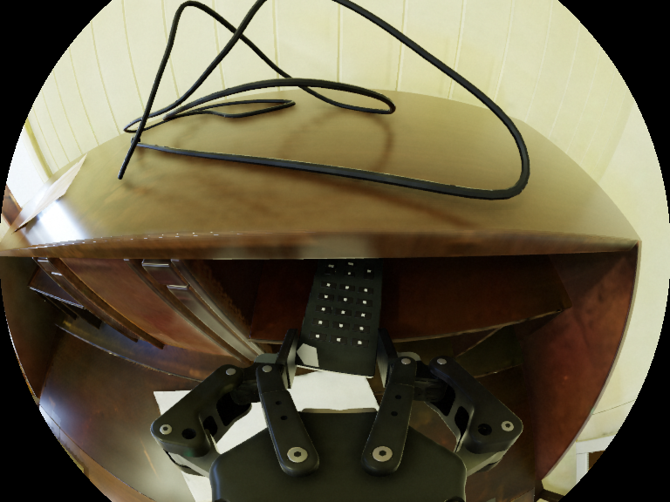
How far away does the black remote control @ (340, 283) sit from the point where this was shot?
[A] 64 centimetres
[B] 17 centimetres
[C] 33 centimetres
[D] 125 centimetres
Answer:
[B] 17 centimetres
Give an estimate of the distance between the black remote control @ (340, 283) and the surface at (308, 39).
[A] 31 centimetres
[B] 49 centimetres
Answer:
[A] 31 centimetres
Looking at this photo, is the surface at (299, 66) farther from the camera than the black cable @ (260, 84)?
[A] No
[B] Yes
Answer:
[B] Yes
